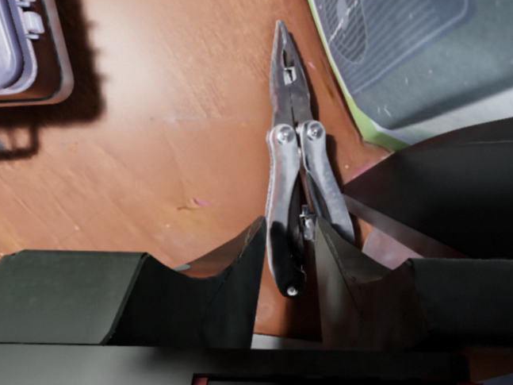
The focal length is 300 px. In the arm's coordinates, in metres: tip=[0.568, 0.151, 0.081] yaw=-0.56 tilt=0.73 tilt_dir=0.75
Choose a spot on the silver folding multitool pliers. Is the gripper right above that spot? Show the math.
Silver folding multitool pliers: at (305, 144)
Where the gripper would land: (283, 204)
Offset right in the image ≈ 0.013 m
Offset up in the image ≈ 0.033 m
Image right, in the arm's axes = (cos(yaw), sin(yaw)) = (cos(-0.56), sin(-0.56)) = (0.847, -0.531)
Image up, in the arm's axes = (-sin(yaw), cos(yaw)) = (0.531, 0.847)
Move = offset right * image right + offset up * image up = 0.013 * (0.847, -0.531) + 0.033 * (0.531, 0.847) = (0.029, 0.021) m
Target = tip + move = (0.568, 0.151) + (0.029, 0.021) = (0.597, 0.172) m
Distance to move = sqrt(0.029^2 + 0.021^2) = 0.036 m
Lined up (within 0.02 m)? 0.036 >= 0.02, so no
